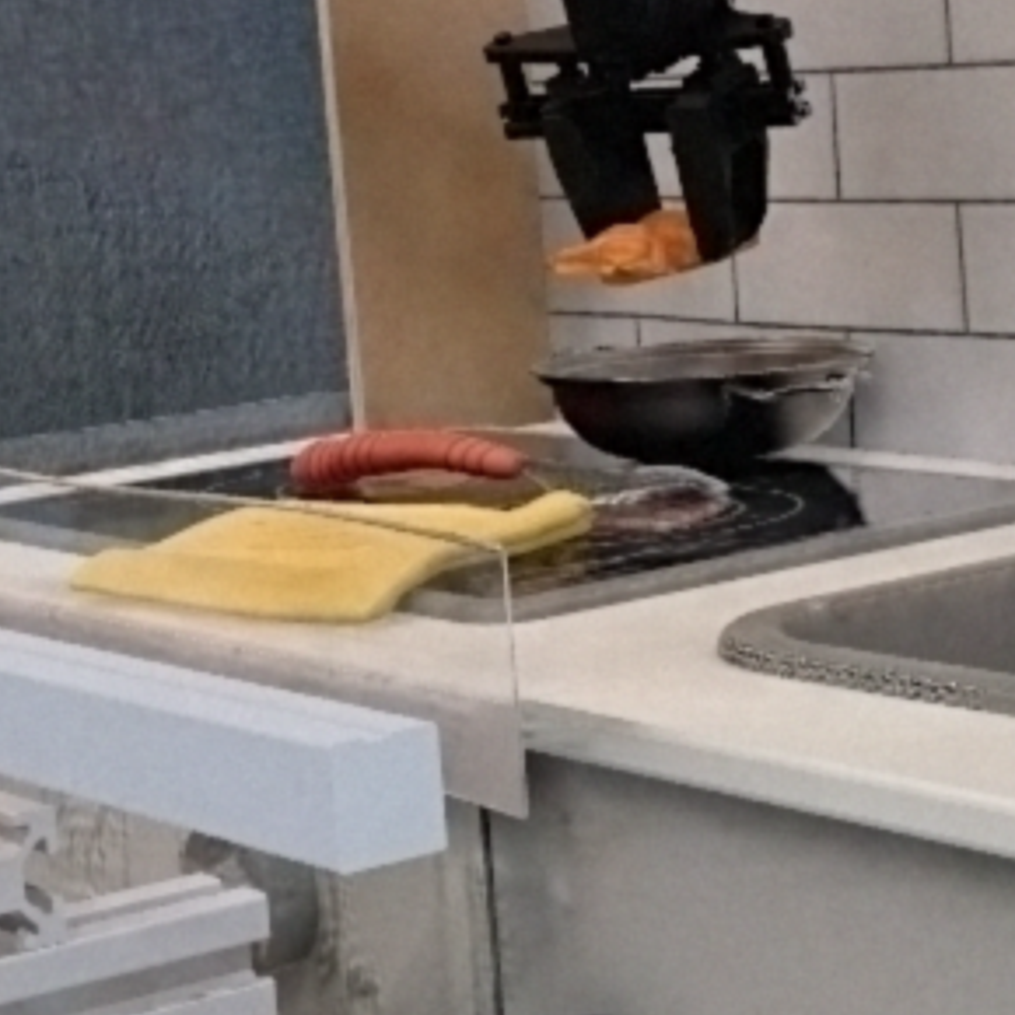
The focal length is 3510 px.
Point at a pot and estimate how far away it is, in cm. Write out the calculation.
Location: (621, 386)
Endpoints: (556, 408), (850, 392)
Size in the image = sqrt((850 - 556)**2 + (408 - 392)**2) = 294 px
Real size ~ 8.3 cm
Depth = focal length * real size / size in the image = 3510 * 8.3 / 294 = 99.1 cm
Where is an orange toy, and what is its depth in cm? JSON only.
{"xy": [663, 250], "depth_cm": 98.4}
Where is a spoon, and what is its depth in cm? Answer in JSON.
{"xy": [393, 456], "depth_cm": 98.0}
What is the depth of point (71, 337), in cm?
127.3
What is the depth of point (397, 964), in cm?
77.7
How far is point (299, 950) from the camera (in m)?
0.803
